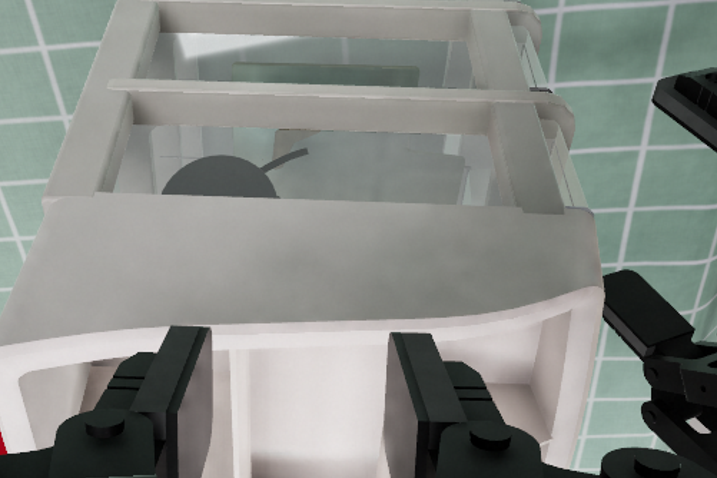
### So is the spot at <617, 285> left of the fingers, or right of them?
I'm going with right.

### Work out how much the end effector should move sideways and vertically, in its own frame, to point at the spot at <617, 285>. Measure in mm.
Shift 124 mm right and 45 mm down.

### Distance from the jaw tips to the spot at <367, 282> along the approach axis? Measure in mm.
Looks like 75 mm.

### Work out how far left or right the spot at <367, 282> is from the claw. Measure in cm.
It's 1.6 cm right.

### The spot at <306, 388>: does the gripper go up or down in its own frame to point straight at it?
Shift down.

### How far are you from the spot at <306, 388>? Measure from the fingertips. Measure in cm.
14.1 cm from the fingertips.

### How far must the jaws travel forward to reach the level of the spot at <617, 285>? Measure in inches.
Looks like 8.3 in.

